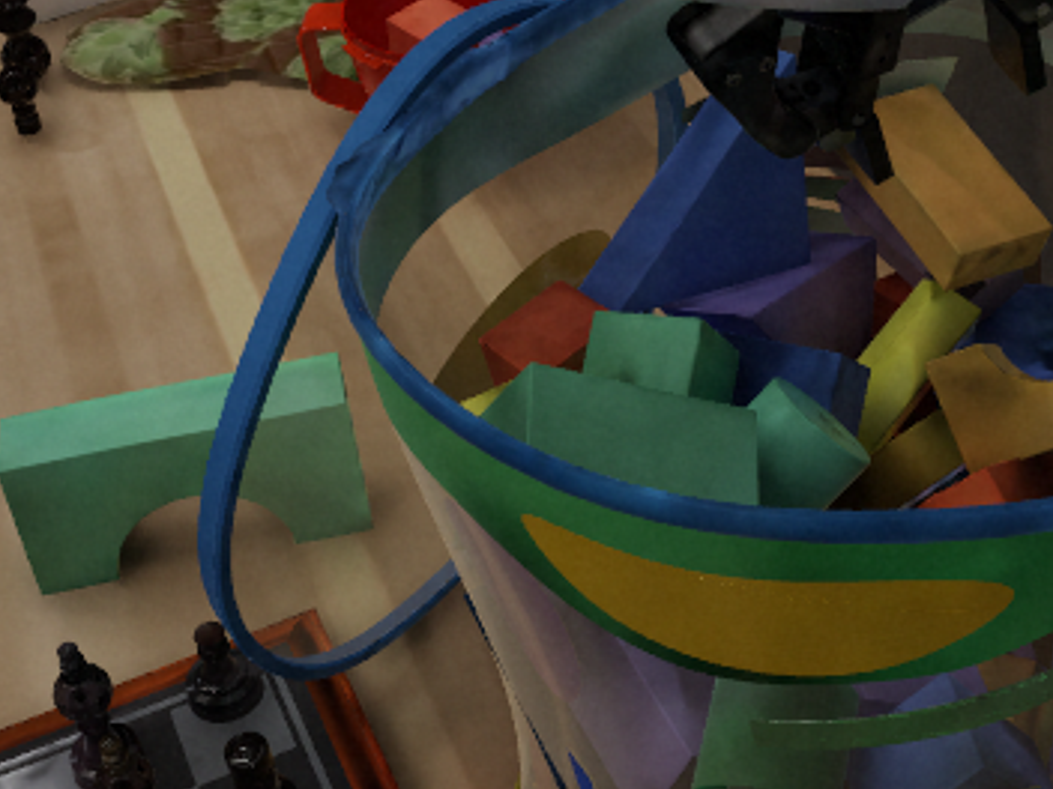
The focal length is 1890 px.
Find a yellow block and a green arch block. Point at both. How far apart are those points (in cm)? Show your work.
Yellow block: at (931, 204), depth ~ 63.6 cm
Green arch block: at (82, 497), depth ~ 80.6 cm
Offset across the image ~ 33.6 cm
Depth offset = 80.6 - 63.6 = 17.0 cm
Straight-line distance = sqrt(offset across the image**2 + depth offset**2) = sqrt(33.6**2 + 17.0**2) = 37.7 cm
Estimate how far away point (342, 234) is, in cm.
53.2
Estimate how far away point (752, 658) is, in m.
0.432
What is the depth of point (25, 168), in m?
1.132
